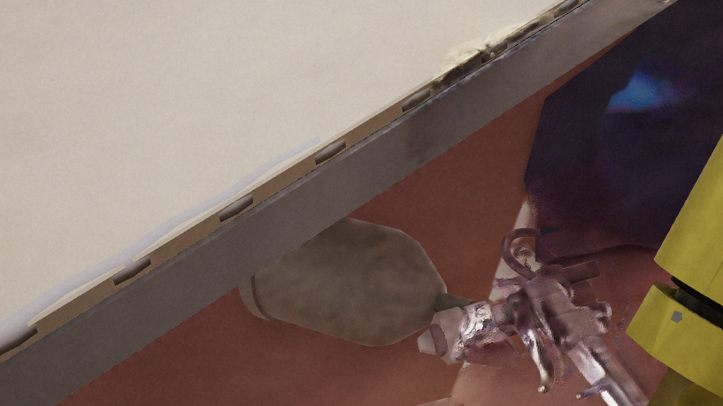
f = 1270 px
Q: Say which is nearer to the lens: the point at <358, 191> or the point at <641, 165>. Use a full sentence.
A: Measured from the camera, the closer of the point at <358, 191> and the point at <641, 165> is the point at <358, 191>.
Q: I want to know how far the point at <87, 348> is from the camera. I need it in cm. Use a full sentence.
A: Looking through the camera, the point at <87, 348> is about 42.6 cm away.
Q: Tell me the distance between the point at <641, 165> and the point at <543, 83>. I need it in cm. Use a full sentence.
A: The point at <641, 165> and the point at <543, 83> sit about 56.4 cm from each other.
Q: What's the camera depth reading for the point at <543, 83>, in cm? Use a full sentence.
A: The distance from the camera to the point at <543, 83> is 54.2 cm.
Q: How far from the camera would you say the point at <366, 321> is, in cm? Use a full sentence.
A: The point at <366, 321> appears at a camera distance of 89.2 cm.
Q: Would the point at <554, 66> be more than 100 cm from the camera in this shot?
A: No
